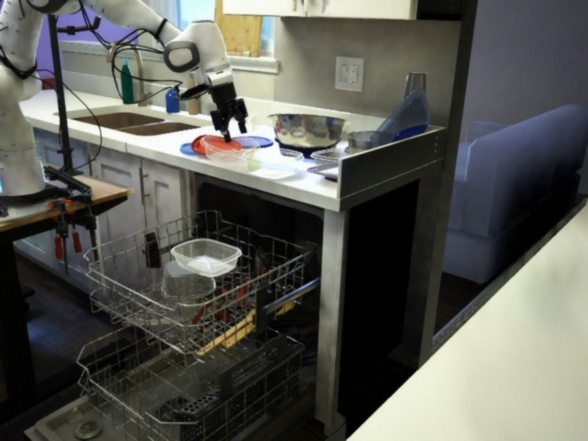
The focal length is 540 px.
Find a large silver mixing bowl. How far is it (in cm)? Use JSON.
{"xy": [291, 125], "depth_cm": 175.7}
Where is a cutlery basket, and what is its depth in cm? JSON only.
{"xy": [225, 376], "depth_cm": 145.0}
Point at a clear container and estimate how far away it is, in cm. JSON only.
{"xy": [287, 167], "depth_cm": 163.3}
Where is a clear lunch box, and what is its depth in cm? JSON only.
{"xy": [215, 265], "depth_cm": 158.6}
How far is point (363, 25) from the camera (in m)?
2.013
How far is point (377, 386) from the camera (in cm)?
216.1
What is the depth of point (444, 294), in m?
2.903
